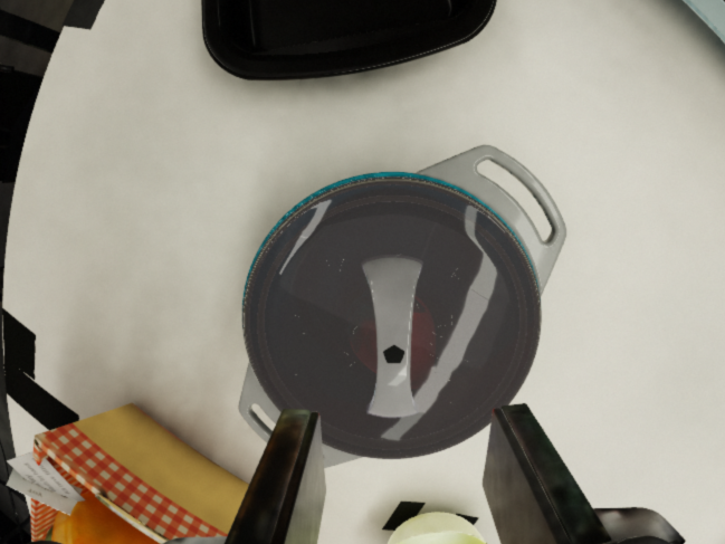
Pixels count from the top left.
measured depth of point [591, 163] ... 193 millimeters
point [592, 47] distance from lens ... 178 millimeters
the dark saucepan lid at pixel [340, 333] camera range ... 129 millimeters
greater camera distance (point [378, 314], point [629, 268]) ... point [629, 268]
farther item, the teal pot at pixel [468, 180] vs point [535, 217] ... point [535, 217]
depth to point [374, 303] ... 120 millimeters
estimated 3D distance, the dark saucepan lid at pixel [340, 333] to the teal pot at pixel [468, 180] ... 67 millimeters
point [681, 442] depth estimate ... 231 millimeters
